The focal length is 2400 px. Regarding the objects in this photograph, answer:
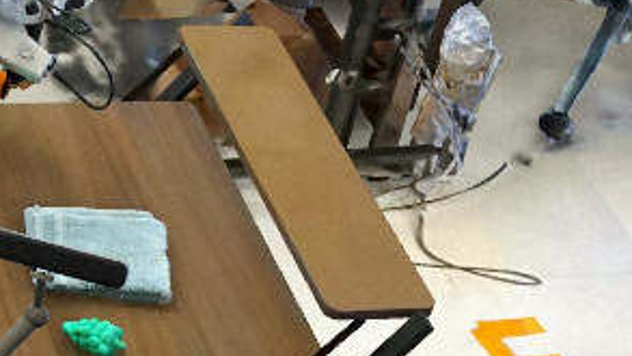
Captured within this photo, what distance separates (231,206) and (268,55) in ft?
0.766

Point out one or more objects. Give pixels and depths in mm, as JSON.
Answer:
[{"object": "green toy grapes", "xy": [102, 337], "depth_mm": 2892}]

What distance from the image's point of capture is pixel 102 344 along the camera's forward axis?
2.897 m

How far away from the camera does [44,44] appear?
4.797 m

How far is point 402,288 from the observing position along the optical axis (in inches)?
116.50

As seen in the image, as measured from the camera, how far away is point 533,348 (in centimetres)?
433.2

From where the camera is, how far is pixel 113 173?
3242 millimetres

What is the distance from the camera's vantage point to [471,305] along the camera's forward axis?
4.396 metres

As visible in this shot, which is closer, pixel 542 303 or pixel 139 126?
pixel 139 126

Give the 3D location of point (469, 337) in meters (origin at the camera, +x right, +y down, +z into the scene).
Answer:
(0.274, 0.285, 4.314)

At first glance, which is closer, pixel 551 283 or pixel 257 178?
pixel 257 178

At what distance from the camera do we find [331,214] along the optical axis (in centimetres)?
305.2

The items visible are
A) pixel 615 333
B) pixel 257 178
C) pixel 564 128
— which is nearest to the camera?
pixel 257 178

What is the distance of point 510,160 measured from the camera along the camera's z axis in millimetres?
4831

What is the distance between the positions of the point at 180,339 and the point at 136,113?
0.496 meters

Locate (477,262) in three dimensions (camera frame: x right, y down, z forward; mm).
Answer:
(303, 157, 4514)

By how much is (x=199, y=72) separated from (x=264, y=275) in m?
0.312

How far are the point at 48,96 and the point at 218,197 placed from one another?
1.458m
